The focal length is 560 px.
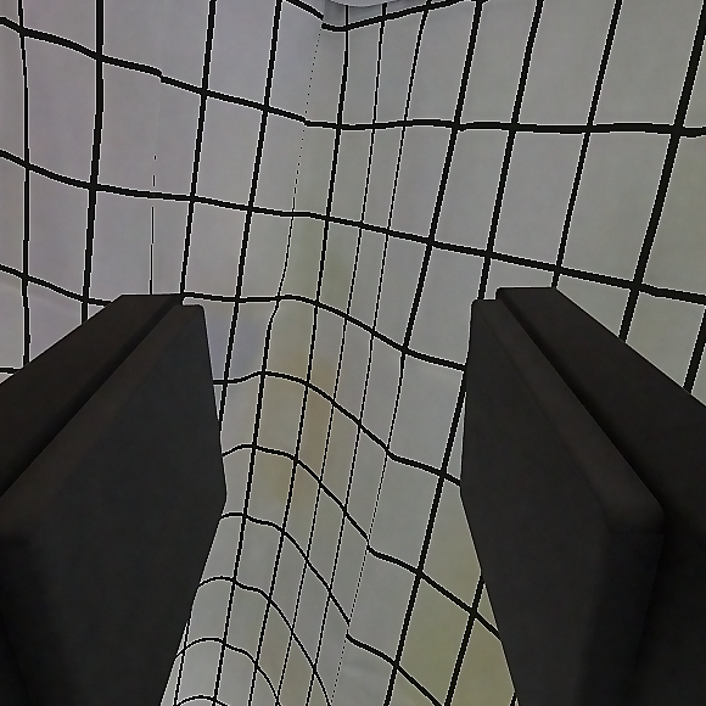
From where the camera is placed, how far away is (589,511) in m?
0.03

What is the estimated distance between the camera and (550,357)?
4.6 cm

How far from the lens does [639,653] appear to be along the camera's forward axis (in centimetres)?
3.3

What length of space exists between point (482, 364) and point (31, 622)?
0.140 feet

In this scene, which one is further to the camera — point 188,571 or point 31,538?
point 188,571

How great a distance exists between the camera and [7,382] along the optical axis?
0.140 ft

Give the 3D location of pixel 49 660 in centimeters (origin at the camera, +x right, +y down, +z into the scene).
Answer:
(-1.8, 1.8, 3.3)

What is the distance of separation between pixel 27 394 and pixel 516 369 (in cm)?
3.7

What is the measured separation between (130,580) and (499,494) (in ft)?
0.10

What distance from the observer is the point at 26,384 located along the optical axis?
0.139 feet

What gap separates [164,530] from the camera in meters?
0.05

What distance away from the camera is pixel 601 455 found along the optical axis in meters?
0.03

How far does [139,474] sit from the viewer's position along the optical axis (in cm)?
4.4

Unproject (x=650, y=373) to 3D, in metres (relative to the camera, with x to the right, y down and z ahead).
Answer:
(0.022, 0.001, 0.042)

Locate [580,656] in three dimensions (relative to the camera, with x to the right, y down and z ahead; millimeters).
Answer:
(13, 18, 34)

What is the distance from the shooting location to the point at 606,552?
0.099 feet

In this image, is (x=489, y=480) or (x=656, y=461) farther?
(x=489, y=480)

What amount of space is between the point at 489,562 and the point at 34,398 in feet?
0.14
